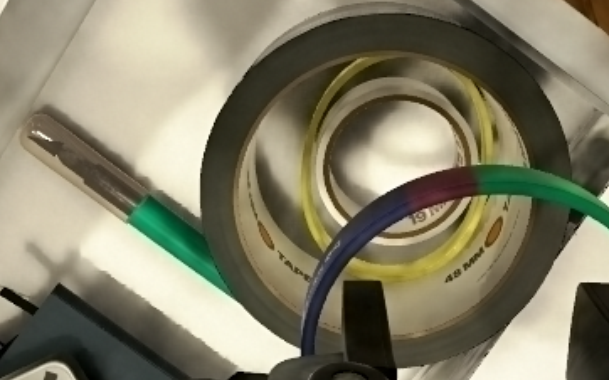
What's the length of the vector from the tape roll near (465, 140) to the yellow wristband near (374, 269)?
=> The tape roll near (465, 140) and the yellow wristband near (374, 269) are 5 cm apart.
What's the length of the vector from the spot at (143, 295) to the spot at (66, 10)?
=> The spot at (143, 295) and the spot at (66, 10) are 10 cm apart.
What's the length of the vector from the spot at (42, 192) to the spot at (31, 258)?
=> The spot at (42, 192) and the spot at (31, 258) are 2 cm apart.
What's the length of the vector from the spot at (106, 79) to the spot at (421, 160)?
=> The spot at (106, 79) and the spot at (421, 160) are 10 cm apart.
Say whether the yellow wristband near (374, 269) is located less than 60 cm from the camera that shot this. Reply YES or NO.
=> YES.
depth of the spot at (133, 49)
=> From the viewpoint of this photo, the spot at (133, 49) is 28 cm away.
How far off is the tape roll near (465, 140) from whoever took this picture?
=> From the lens, the tape roll near (465, 140) is about 26 cm away.
